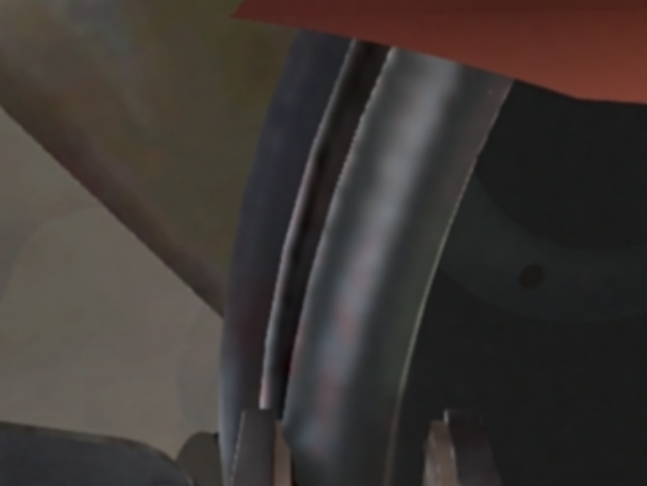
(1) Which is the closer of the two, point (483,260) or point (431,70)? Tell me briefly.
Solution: Checking point (483,260) against point (431,70), the one with less depth is point (431,70).
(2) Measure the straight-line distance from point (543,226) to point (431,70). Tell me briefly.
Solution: The direct distance between point (543,226) and point (431,70) works out to 23.5 cm.
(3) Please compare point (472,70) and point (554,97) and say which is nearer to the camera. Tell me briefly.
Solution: Comparing how far point (472,70) and point (554,97) are from the camera, the nearer is point (472,70).
